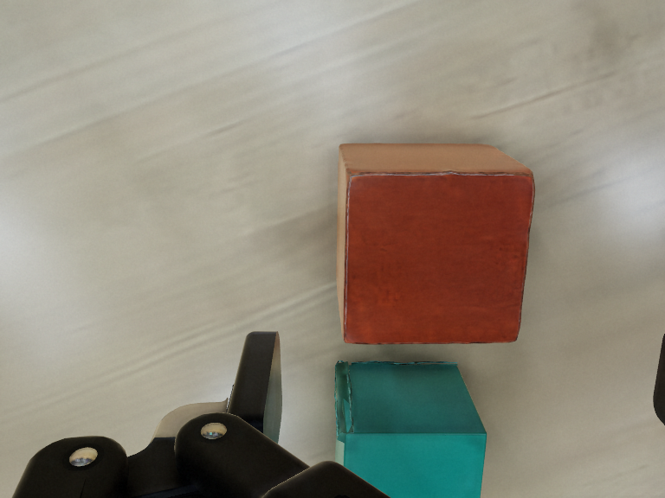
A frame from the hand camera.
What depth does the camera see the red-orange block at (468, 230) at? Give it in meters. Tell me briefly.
The camera is separated from the red-orange block at (468, 230) by 0.182 m.
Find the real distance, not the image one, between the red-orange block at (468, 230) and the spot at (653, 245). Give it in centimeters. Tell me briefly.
The distance from the red-orange block at (468, 230) to the spot at (653, 245) is 9.6 cm.
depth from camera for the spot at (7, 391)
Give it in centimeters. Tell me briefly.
The distance from the camera to the spot at (7, 391) is 24.6 cm.
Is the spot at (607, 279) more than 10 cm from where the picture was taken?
yes
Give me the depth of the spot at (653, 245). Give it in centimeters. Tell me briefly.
From the lens, the spot at (653, 245) is about 23.9 cm away.
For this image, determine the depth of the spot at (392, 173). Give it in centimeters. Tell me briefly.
Along the camera's viewing axis, the spot at (392, 173) is 17.6 cm out.
